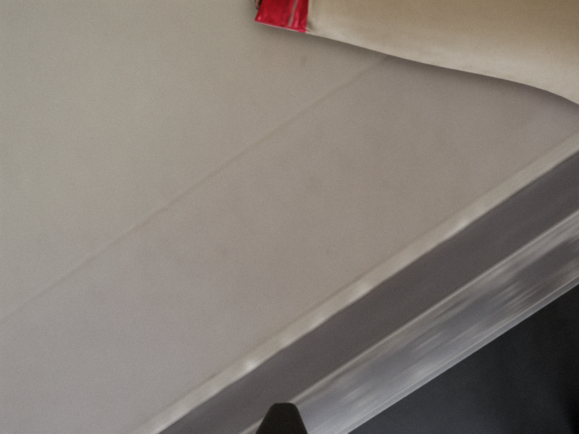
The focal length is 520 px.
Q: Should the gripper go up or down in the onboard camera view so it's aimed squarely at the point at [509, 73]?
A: up
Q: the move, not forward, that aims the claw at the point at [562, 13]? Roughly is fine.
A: 6 centimeters to the right, 8 centimeters up
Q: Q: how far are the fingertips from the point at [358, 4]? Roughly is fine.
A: approximately 9 centimeters
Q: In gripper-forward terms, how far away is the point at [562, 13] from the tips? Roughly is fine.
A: approximately 5 centimeters
